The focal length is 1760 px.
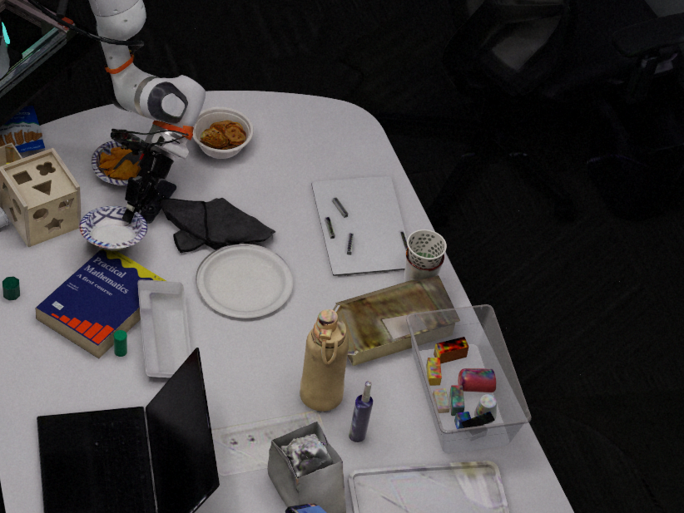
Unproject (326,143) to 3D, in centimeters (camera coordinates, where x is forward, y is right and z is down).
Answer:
(436.8, -3.8, -28.1)

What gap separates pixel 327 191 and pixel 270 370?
0.557 meters

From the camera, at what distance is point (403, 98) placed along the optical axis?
559.9cm

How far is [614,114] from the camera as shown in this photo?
16.793ft

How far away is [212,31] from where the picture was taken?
572.6 centimetres

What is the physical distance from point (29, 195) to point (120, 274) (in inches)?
10.85

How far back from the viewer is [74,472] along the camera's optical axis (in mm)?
3655

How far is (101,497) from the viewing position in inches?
142.47

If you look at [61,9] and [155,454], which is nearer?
[155,454]

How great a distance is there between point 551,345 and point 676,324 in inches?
15.36

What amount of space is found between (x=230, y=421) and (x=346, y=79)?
2079 millimetres

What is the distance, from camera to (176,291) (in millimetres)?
3961

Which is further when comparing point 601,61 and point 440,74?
point 440,74

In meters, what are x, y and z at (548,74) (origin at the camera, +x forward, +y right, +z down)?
(4.910, 0.578, -0.509)

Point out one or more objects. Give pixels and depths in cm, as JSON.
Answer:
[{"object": "black laptop", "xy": [88, 456], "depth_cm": 368.4}, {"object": "white rectangular board", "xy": [373, 215], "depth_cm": 420.7}, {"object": "white plate", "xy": [253, 291], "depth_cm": 403.2}, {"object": "chair", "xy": [542, 6], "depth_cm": 479.0}, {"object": "clear plastic bin lid", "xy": [480, 510], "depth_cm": 368.6}, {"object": "patterned bowl", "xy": [110, 226], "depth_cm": 404.3}]

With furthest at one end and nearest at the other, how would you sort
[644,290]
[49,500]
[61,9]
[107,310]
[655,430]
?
[644,290], [655,430], [61,9], [107,310], [49,500]

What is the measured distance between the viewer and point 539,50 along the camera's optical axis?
16.152 ft

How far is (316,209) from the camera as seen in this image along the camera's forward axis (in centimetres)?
421.8
